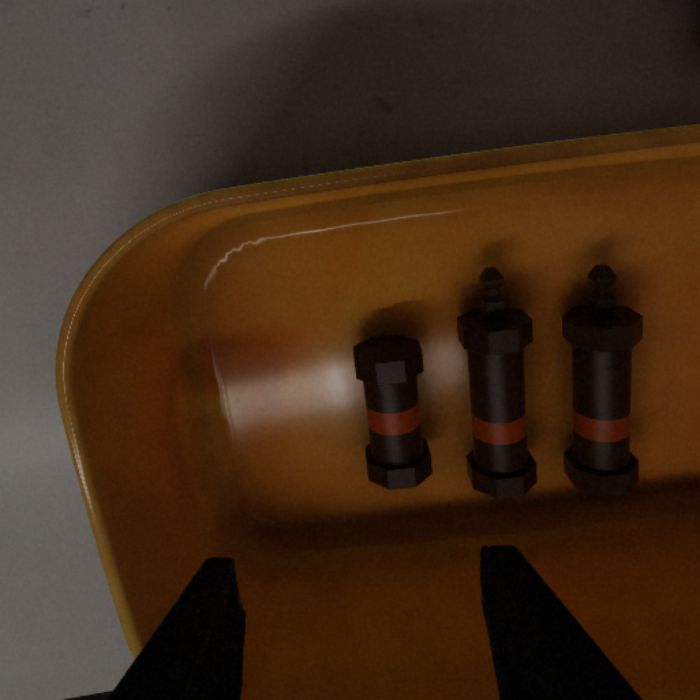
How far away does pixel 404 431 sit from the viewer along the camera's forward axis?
0.633ft

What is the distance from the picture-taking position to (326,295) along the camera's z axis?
0.194 metres

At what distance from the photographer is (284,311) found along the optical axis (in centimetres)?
19.6

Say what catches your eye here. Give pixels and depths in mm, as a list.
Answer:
- long brown cylinder (601, 382): 189 mm
- short brown cylinder (395, 419): 191 mm

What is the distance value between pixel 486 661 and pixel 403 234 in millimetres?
138

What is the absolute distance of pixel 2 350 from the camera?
7.95 inches

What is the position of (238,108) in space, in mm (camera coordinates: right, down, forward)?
(-35, -76, 173)

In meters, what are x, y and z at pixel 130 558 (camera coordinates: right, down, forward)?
(-0.060, 0.056, 0.161)

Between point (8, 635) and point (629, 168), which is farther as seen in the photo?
point (8, 635)

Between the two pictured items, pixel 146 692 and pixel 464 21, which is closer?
pixel 146 692

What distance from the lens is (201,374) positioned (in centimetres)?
20.1

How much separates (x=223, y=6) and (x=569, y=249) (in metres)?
0.134

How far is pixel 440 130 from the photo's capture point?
17.8 cm

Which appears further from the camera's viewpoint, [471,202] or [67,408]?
[471,202]

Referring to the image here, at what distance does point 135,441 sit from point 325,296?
75 mm

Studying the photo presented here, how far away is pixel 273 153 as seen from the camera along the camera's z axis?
0.179 metres

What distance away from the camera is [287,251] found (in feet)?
0.617

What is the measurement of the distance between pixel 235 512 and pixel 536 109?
0.177 m
